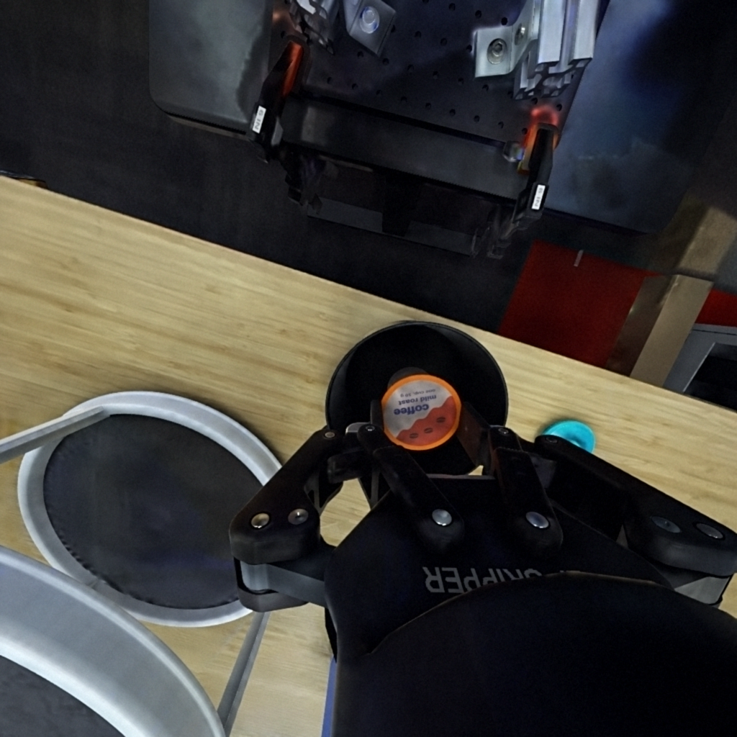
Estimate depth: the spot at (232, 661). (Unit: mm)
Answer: 385
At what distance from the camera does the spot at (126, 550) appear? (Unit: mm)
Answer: 310
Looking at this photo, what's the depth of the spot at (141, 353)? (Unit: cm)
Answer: 26.8
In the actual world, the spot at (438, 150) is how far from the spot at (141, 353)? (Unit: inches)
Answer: 14.9
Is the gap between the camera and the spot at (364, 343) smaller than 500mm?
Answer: yes
